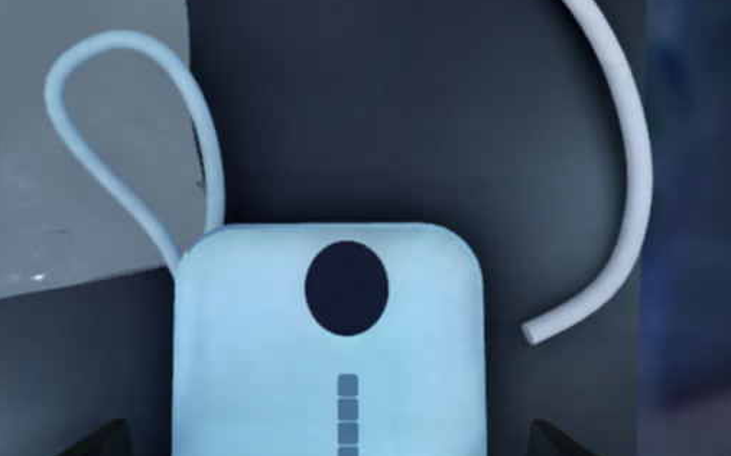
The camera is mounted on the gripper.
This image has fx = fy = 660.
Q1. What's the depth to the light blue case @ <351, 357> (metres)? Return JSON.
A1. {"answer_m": 0.15}

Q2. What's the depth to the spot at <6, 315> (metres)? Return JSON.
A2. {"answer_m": 0.17}

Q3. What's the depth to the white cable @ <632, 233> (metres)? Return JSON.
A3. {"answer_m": 0.17}

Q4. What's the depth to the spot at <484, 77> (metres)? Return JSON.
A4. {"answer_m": 0.18}

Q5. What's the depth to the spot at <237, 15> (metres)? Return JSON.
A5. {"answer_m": 0.18}

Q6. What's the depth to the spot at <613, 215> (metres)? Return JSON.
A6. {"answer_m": 0.18}

